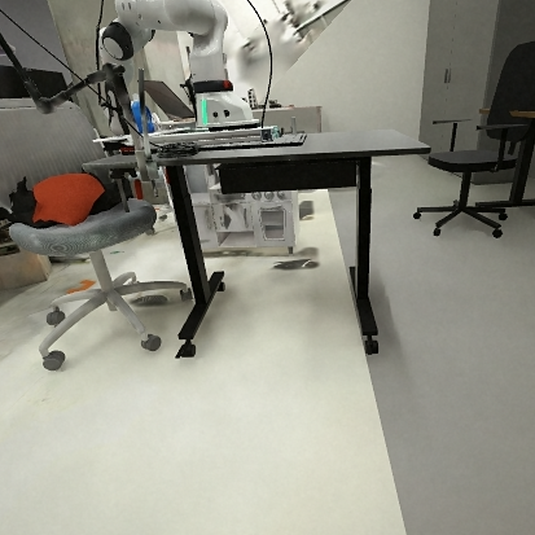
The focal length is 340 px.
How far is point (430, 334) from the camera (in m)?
1.381
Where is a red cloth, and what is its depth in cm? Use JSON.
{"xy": [61, 196], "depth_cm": 125.8}
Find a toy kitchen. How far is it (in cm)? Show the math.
Position in the image: (281, 232)
Endpoints: (271, 201), (274, 247)
Size in the image = sqrt((274 - 271)**2 + (247 - 201)**2) = 46 px
Physical size ~ 29.2 cm
Depth = focal length * physical size / size in the image = 340 * 29.2 / 46 = 215.8 cm
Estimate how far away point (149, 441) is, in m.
1.031
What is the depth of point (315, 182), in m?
1.180
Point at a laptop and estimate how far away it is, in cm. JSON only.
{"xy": [161, 93], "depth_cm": 186.3}
